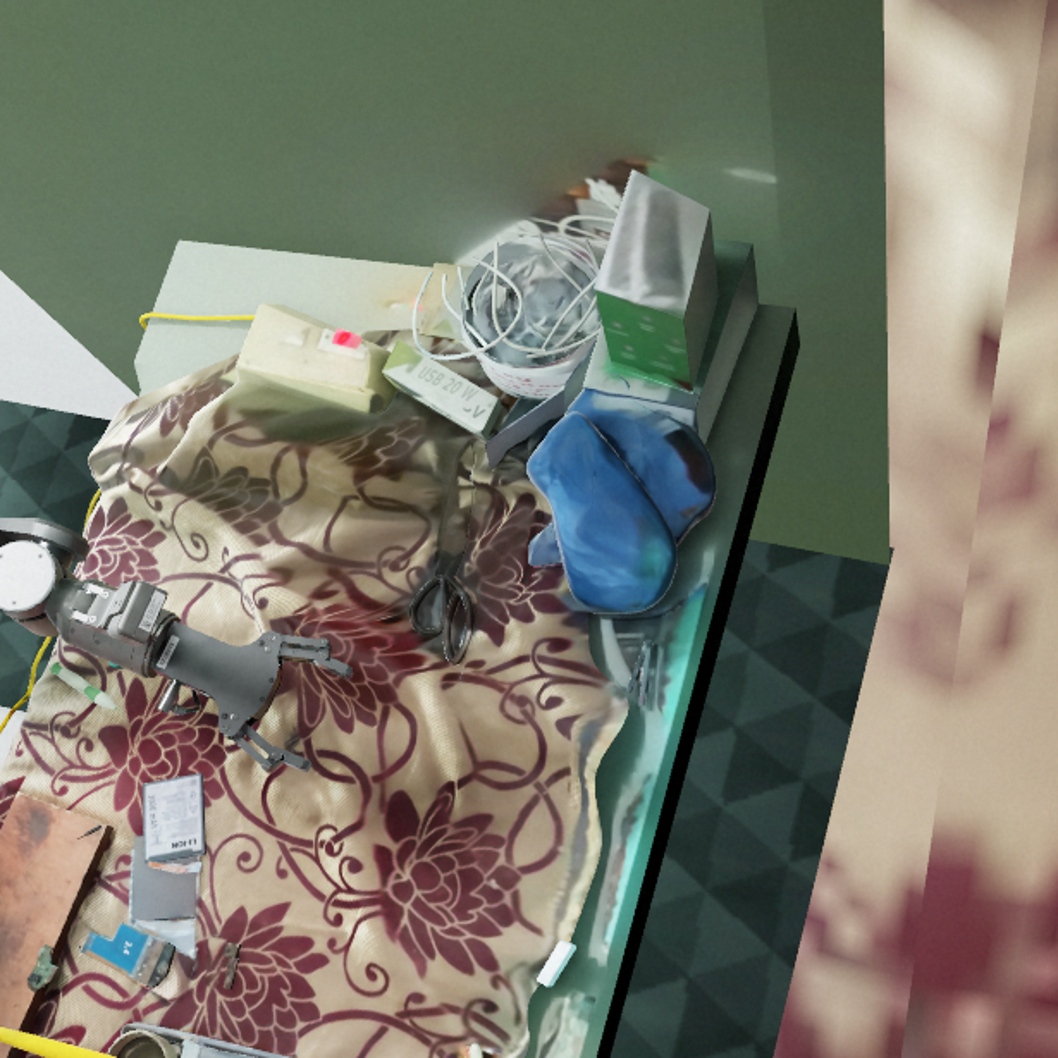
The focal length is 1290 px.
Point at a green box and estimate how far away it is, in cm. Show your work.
Pixel: (666, 238)
Edges: (632, 373), (688, 197)
Size in pixels = √((688 - 632)² + (373 - 197)²) = 185 px
True size ≈ 15.9 cm
Depth = focal length × true size / size in pixels = 1290 × 15.9 / 185 = 110.9 cm
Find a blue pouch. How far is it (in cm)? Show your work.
Pixel: (602, 487)
Edges: (564, 571), (674, 419)
Size in pixels = √((674 - 564)² + (571 - 419)²) = 188 px
True size ≈ 16.6 cm
Depth = focal length × true size / size in pixels = 1290 × 16.6 / 188 = 113.9 cm
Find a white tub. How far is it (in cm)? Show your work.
Pixel: (523, 334)
Edges: (507, 242), (507, 391)
Size in pixels = 391 - 242 = 149 px
True size ≈ 14.2 cm
Depth = focal length × true size / size in pixels = 1290 × 14.2 / 149 = 122.9 cm
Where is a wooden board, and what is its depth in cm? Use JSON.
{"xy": [28, 848], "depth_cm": 124.1}
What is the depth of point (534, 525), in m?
1.203
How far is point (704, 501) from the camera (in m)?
1.134
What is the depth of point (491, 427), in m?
1.261
